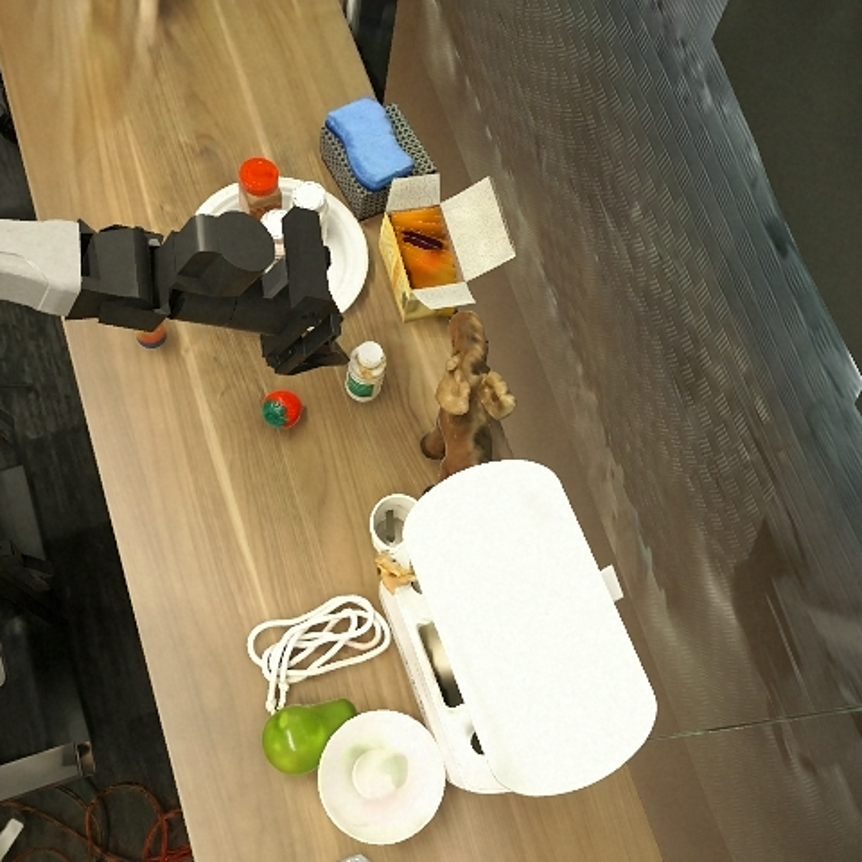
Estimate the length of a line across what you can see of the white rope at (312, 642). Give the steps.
Physical size: about 13.1 cm
Edge pixels: (262, 671), (373, 608)
Apparent size = sqrt((373 - 262)^2 + (671 - 608)^2) = 128 px
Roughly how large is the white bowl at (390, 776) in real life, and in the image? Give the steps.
Physical size: about 12.1 cm
Edge pixels: (381, 711), (381, 843)
Apparent size = 843 - 711 = 132 px
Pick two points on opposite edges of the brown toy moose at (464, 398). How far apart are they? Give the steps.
Physical size: about 8.2 cm
Edge pixels: (436, 392), (513, 410)
Apparent size = sqrt((513 - 436)^2 + (410 - 392)^2) = 79 px
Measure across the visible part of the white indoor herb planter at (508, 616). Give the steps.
Physical size: about 25.4 cm
Edge pixels: (457, 474), (571, 789)
Apparent size = sqrt((571 - 457)^2 + (789 - 474)^2) = 335 px
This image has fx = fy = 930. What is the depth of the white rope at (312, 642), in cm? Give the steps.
Distance from the camera = focal length * physical size / apparent size = 930 * 13.1 / 128 = 95.2 cm
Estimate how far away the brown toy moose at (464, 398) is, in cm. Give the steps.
Distance from the camera = focal length * physical size / apparent size = 930 * 8.2 / 79 = 96.5 cm
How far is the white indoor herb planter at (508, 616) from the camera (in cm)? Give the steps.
Distance from the camera = focal length * physical size / apparent size = 930 * 25.4 / 335 = 70.5 cm
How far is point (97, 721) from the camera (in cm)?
189.7
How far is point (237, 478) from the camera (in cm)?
103.9
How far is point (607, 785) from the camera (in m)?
0.994
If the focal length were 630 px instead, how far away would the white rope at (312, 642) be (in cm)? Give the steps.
Distance from the camera = focal length * physical size / apparent size = 630 * 13.1 / 128 = 64.5 cm
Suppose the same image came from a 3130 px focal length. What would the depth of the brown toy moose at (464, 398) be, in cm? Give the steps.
Distance from the camera = focal length * physical size / apparent size = 3130 * 8.2 / 79 = 324.9 cm
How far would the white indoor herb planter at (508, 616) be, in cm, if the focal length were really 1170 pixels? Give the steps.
Distance from the camera = focal length * physical size / apparent size = 1170 * 25.4 / 335 = 88.7 cm
